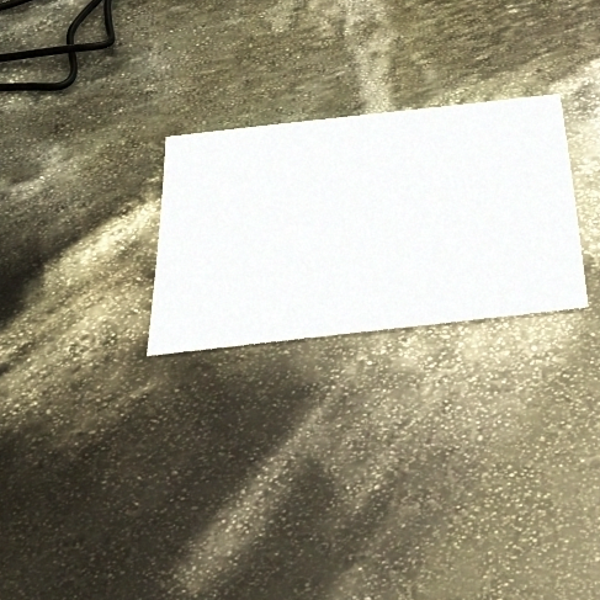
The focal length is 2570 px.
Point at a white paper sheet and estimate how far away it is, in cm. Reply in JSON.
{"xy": [244, 264], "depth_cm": 160.2}
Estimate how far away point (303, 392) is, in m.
1.50
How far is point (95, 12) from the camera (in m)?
1.85
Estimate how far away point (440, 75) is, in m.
1.75
